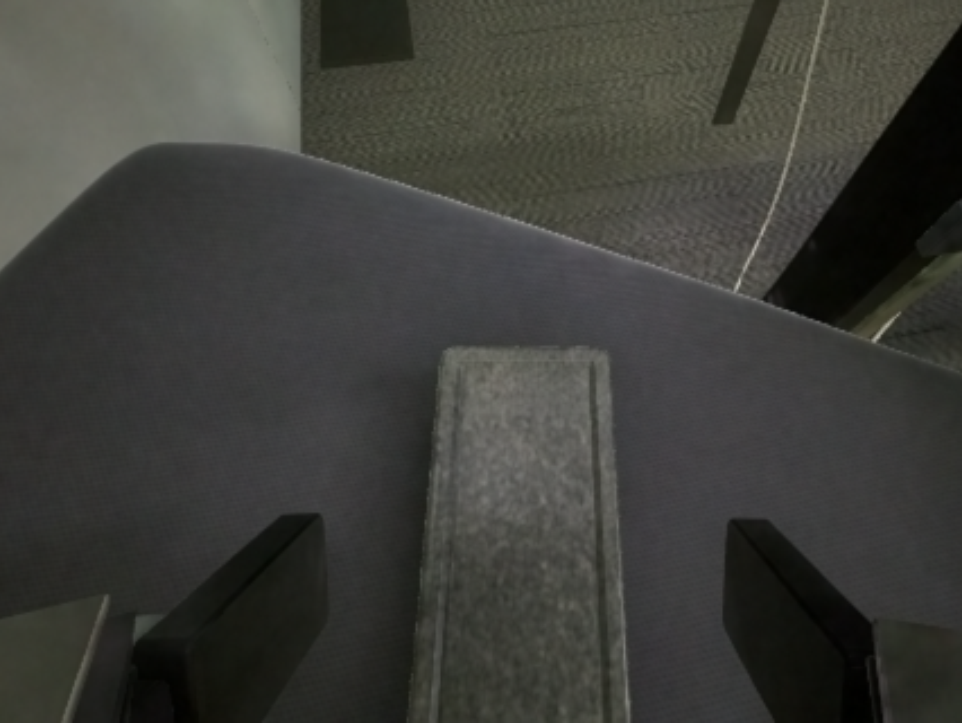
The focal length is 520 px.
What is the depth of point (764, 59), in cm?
139.1
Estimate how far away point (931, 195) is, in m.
0.354
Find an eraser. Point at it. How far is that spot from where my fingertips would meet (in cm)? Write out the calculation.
Where the fingertips would meet: at (528, 546), depth ~ 10.3 cm
Eraser: at (504, 471), depth ~ 13.5 cm
Forward = object depth - fingertip depth = 13.5 - 10.3 = 3.2 cm
Right of the fingertips ~ -0.7 cm
Down from the fingertips ~ -0.8 cm
Straight-line distance = sqrt(forward**2 + right**2 + down**2) = sqrt(3.2**2 + (-0.7)**2 + (-0.8)**2) = 3.4 cm
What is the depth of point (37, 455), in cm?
15.5
